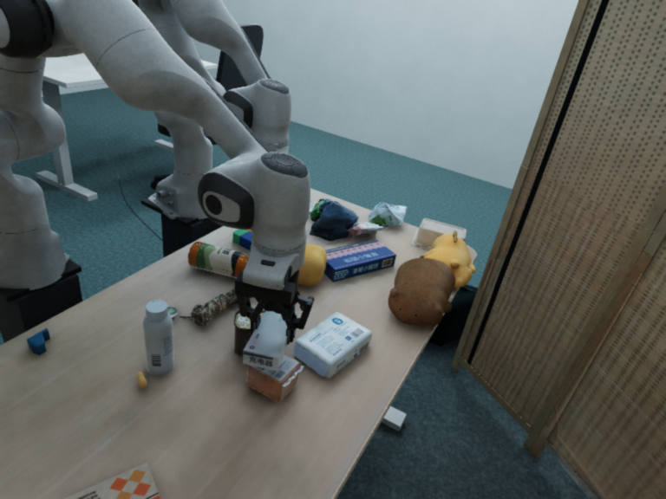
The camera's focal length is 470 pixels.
1. depth from camera for the amber tea bottle at x=225, y=262
I'd say 1169 mm.
2. Do you think the white tissue pack at x=345, y=335 or the spot at x=522, y=191 is closer to the camera?
Going with the white tissue pack at x=345, y=335.
3. Length of the straight line joining the white tissue pack at x=345, y=335 and the small white box at x=272, y=346?
My estimate is 235 mm.
4. Which has more distance from the camera: the brown plush toy at x=420, y=287 or the white bottle at x=162, y=366?
I'd go with the brown plush toy.
5. I want to know how far the small white box at x=272, y=346 is from the camera.
It's about 814 mm away.
